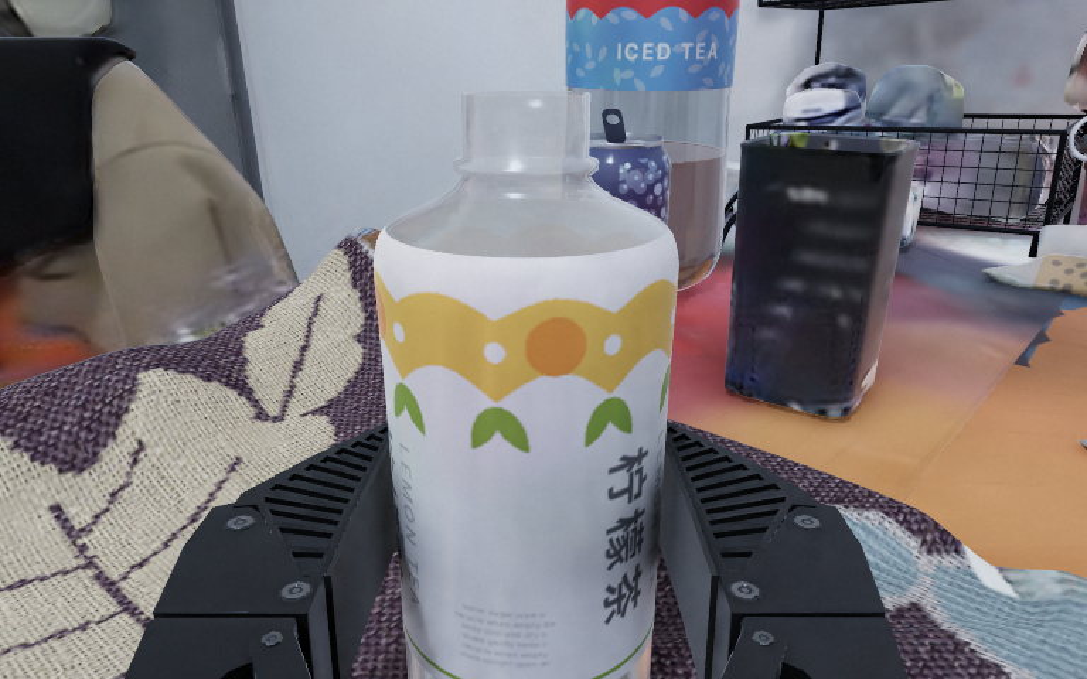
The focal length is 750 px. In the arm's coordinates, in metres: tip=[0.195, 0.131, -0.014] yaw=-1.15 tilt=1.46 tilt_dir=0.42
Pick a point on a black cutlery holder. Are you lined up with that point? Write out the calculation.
Black cutlery holder: pixel (803, 282)
Where the gripper would land, going straight down: (531, 647)
Gap right in the picture ≈ 0.122 m
Gap up in the picture ≈ 0.157 m
Picture right, in the arm's axes = (cos(yaw), sin(yaw)) = (cos(-1.15), sin(-1.15)) = (0.408, -0.913)
Picture up, in the arm's axes = (-sin(yaw), cos(yaw)) = (0.913, 0.408)
Move = gap right × picture right + gap up × picture up = 0.122 × (0.408, -0.913) + 0.157 × (0.913, 0.408) = (0.193, -0.047) m
Target = tip + move = (0.195, 0.131) + (0.193, -0.047) = (0.388, 0.084) m
Distance to move = √(0.193² + (-0.047)²) = 0.199 m
Lined up (within 0.02 m)? 0.199 ≥ 0.02, so no
